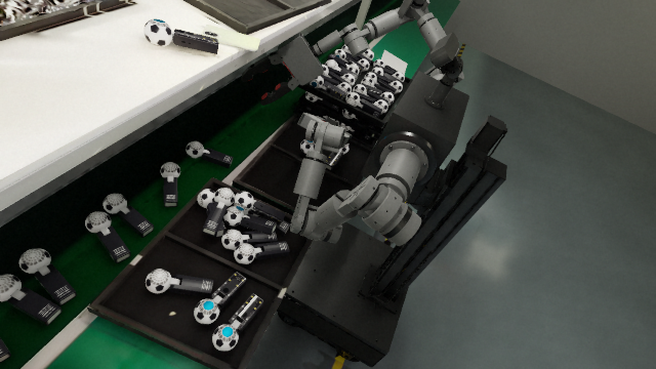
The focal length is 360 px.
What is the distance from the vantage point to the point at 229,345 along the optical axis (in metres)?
0.918

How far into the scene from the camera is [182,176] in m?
1.328

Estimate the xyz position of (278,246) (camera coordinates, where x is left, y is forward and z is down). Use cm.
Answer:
(16.1, 117.6, 20.1)

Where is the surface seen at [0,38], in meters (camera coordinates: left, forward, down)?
(0.692, 0.766, -0.309)

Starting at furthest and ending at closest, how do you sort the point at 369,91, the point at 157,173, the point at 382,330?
the point at 369,91
the point at 382,330
the point at 157,173

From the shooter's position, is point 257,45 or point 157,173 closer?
point 257,45

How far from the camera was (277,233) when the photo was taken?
4.102 feet

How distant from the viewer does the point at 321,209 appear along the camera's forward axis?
3.127ft

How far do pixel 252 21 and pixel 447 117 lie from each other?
67.8 cm

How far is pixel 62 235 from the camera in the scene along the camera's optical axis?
1.057 meters

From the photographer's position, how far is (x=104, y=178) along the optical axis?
1227 mm

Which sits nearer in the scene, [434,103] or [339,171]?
[434,103]

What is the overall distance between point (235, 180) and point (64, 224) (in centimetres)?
53.1

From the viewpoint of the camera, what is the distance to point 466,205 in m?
1.161

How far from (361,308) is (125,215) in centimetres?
98.6

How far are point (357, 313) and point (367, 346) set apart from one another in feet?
0.448

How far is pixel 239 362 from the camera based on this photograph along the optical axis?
3.098 ft
